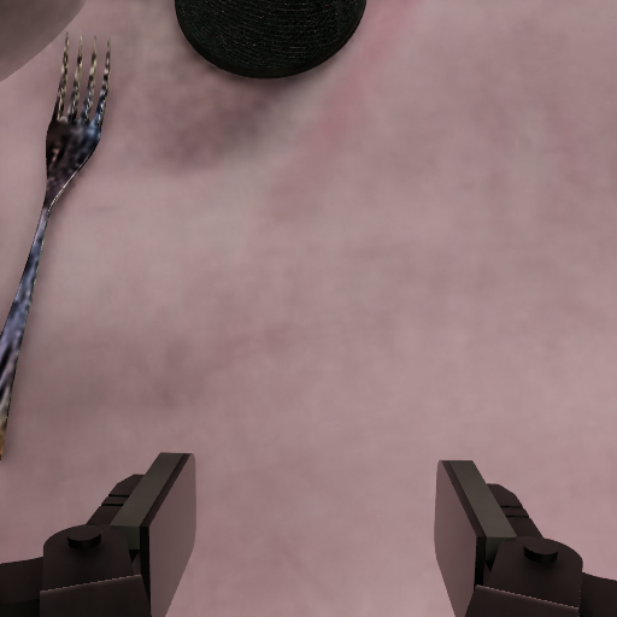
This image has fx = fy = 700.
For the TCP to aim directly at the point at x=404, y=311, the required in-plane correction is 3 cm right and 2 cm up.
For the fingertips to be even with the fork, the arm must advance 16 cm.
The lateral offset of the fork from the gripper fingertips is 11 cm left.
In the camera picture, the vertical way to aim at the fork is up.
